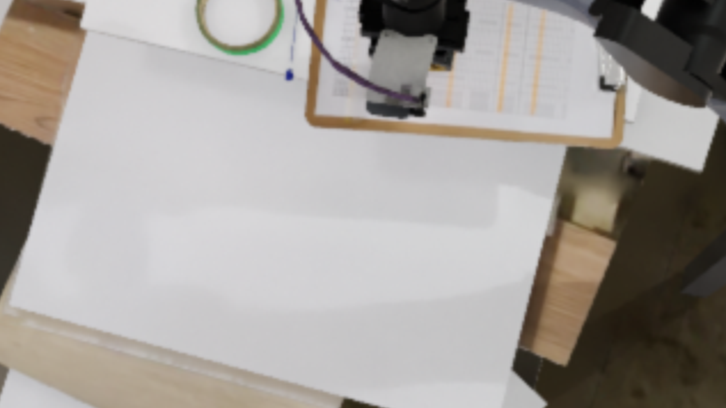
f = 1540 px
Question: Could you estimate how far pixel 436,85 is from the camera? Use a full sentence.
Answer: The camera sees pixel 436,85 at a depth of 1.55 m.

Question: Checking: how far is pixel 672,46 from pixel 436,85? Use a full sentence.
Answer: Between pixel 672,46 and pixel 436,85, the distance is 0.44 m.

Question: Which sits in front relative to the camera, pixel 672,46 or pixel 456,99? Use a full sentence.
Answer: Of pixel 672,46 and pixel 456,99, the one in front from the camera's view is pixel 672,46.

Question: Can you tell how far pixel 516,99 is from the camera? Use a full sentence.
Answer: Pixel 516,99 appears at a camera distance of 1.55 m.

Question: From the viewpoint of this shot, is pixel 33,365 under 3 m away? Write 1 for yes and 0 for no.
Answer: 1

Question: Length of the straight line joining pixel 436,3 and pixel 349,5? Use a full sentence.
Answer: Pixel 349,5 lies at a distance from pixel 436,3 of about 0.22 m.

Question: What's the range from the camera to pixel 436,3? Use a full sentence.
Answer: From the viewpoint of this photo, pixel 436,3 is 1.37 m away.

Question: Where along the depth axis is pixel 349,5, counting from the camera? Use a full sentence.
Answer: The range from the camera to pixel 349,5 is 1.57 m.

